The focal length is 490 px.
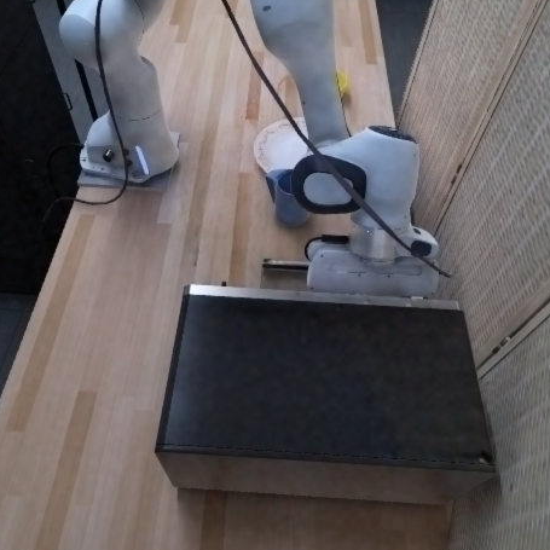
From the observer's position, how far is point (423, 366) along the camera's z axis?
2.161 feet

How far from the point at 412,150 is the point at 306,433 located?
39.6 cm

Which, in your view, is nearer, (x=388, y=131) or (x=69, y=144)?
(x=388, y=131)

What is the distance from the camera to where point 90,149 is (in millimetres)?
1093

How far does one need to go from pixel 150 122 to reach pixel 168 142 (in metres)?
0.081

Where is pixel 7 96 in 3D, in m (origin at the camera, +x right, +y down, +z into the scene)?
(-0.662, -0.443, 1.204)

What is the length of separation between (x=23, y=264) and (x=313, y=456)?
4.561 feet

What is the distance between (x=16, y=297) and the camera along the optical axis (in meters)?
1.842

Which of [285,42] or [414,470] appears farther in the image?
[285,42]

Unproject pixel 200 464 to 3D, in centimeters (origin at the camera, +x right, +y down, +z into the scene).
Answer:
(-9.6, 24.3, 62.4)

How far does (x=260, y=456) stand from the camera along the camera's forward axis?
0.584 metres

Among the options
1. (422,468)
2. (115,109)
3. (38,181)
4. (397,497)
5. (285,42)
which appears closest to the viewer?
(422,468)

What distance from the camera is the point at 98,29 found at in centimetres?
77.1

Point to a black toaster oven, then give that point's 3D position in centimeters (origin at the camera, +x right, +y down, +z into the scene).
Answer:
[395, 385], at (15.8, 14.4, 64.2)

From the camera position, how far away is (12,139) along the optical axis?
1.238 m

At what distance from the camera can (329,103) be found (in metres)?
0.755

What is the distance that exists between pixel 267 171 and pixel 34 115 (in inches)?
27.59

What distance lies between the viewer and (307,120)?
779 millimetres
